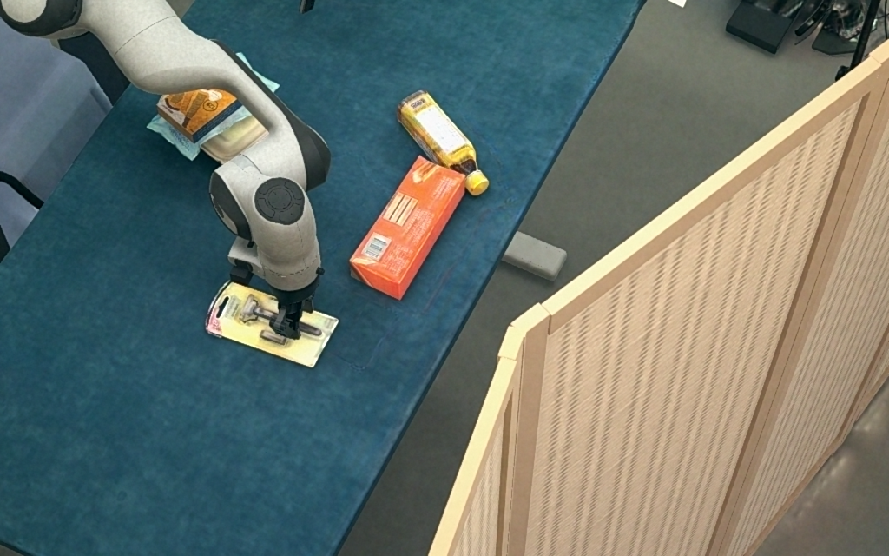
Q1. The yellow bottle located at (419, 104) is how far from the camera?
A1. 2.76 metres

Q2. Figure out the length of the orange red box located at (436, 195).
A2. 0.23 metres

Q3. Does the orange red box located at (436, 195) stretch wider than 0.07 metres?
A3. yep

Q4. How far from the camera would you say the razor is?
A4. 2.61 metres

Q5. How far back from the lens is the orange red box located at (436, 195)?
A5. 2.68 metres

